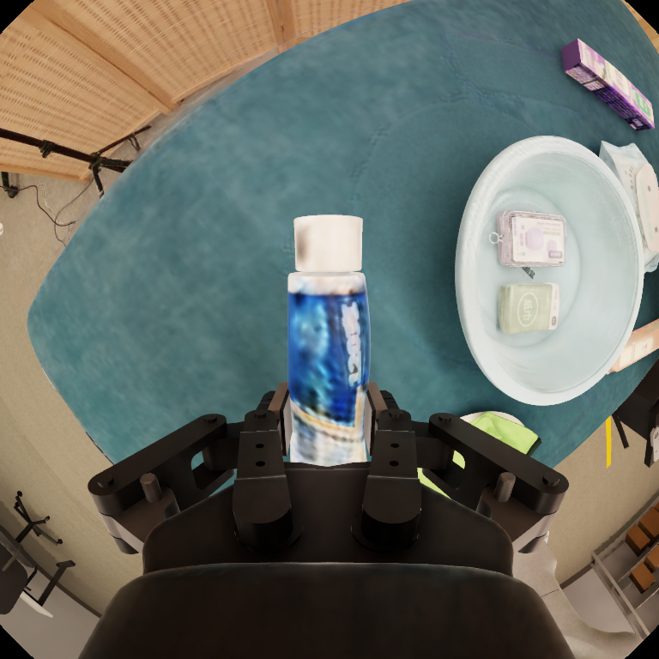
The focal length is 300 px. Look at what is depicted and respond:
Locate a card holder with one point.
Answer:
(513,227)

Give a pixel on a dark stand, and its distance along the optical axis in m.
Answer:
[95,158], 0.642 m

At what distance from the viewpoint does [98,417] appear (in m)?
0.341

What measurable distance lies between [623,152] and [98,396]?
80.6 cm

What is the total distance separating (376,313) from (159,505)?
0.270 metres

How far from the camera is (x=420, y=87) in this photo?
0.246 m

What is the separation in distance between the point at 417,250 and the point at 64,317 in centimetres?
45.3

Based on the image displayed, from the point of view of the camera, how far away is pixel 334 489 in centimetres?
7.0

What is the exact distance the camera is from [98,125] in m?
0.668

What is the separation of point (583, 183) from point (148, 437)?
609 millimetres

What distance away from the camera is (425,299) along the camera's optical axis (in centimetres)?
30.6

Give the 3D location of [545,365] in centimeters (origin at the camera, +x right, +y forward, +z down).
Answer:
(24.0, 27.9, 4.1)

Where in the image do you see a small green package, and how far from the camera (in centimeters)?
(526, 310), 28.2 centimeters

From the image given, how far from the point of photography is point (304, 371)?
123 mm

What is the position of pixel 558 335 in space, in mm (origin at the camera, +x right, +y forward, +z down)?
(282, 303, 7)

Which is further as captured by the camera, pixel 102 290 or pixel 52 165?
pixel 52 165

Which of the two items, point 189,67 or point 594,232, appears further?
point 189,67

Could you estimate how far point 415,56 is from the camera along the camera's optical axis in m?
0.235

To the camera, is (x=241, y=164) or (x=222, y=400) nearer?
(x=241, y=164)

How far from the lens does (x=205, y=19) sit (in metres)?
0.492
